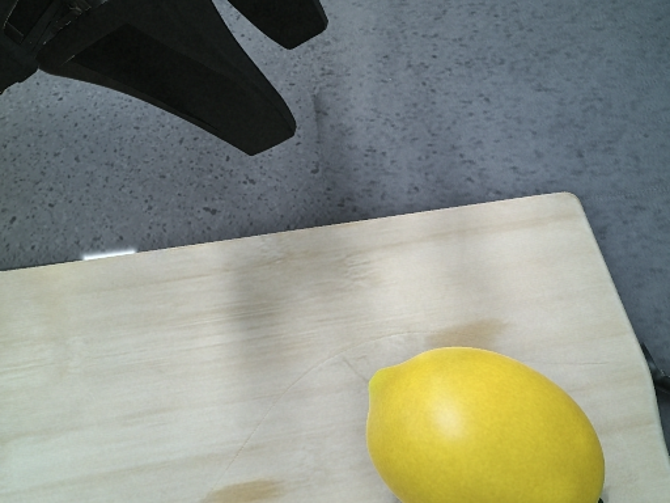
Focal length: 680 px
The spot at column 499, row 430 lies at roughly 21.5 centimetres from the camera.
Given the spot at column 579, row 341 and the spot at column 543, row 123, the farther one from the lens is the spot at column 543, row 123.
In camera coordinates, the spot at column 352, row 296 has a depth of 30.5 centimetres.
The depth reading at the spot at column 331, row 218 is 34.6 centimetres.
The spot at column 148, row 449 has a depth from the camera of 27.1 centimetres.
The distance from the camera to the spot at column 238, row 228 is 34.2 centimetres.
